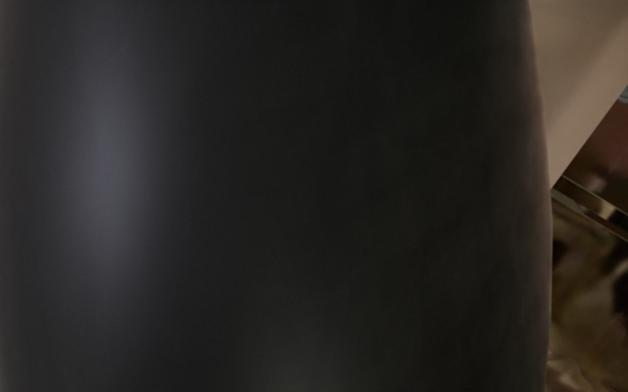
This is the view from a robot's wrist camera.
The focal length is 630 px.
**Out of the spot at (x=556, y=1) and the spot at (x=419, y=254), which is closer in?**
spot at (x=419, y=254)

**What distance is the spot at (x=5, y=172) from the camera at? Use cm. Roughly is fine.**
5

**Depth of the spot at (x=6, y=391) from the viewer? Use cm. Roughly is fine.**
6

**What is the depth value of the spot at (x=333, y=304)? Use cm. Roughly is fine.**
5

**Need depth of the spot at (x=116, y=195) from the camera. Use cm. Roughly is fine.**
5

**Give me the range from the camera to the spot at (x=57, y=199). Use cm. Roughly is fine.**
5

